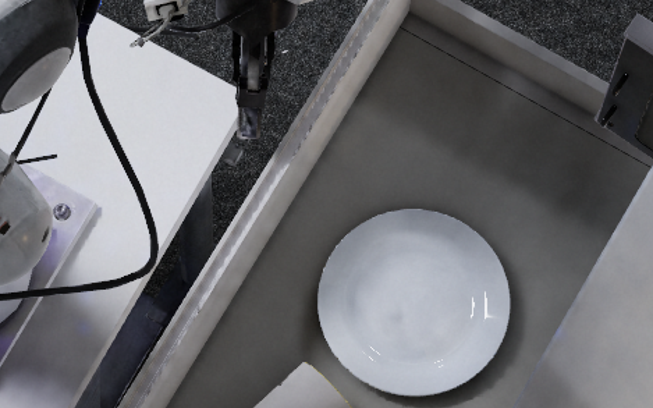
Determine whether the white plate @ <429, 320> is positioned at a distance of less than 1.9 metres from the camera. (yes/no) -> no
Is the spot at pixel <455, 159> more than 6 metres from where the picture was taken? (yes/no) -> no
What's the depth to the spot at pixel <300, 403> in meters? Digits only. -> 2.81
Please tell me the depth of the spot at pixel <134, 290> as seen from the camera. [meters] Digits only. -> 2.87
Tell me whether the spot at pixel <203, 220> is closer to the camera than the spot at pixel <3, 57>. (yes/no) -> no
